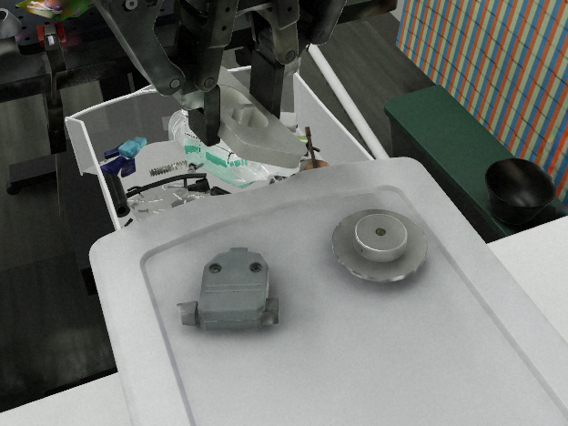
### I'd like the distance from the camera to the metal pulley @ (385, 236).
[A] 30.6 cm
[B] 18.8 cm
A

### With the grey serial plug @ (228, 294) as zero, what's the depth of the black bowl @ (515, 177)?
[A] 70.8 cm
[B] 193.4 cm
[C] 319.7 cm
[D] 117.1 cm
D

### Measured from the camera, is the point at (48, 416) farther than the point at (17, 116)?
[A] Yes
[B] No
B

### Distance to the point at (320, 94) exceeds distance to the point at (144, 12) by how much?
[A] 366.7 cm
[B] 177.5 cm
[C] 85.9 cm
B

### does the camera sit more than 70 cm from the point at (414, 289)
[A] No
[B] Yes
A

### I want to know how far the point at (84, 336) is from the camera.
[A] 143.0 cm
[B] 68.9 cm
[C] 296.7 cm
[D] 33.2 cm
A

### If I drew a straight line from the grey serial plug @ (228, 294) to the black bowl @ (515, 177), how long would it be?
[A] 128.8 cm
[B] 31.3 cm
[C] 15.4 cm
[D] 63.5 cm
A

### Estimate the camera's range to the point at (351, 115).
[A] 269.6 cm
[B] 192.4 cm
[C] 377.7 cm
B

